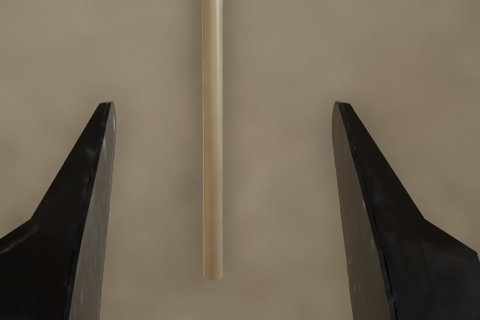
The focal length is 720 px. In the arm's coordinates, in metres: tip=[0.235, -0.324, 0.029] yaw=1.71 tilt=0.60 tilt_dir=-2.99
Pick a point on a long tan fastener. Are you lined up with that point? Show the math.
Long tan fastener: at (213, 55)
Where the gripper would land if it went straight down: (222, 91)
Gap right in the image ~ -0.002 m
Gap up in the image ~ 0.008 m
Image right, in the arm's axes = (cos(yaw), sin(yaw)) = (cos(1.71), sin(1.71)) = (-0.139, 0.990)
Image up, in the arm's axes = (-sin(yaw), cos(yaw)) = (-0.990, -0.139)
Move = gap right * image right + gap up * image up = -0.002 * (-0.139, 0.990) + 0.008 * (-0.990, -0.139) = (-0.008, -0.003) m
Goal = tip + move = (0.235, -0.324) + (-0.008, -0.003) = (0.227, -0.327) m
Length of the move = sqrt((-0.008)**2 + (-0.003)**2) = 0.009 m
Lined up (within 0.02 m)? 0.009 < 0.02, so yes
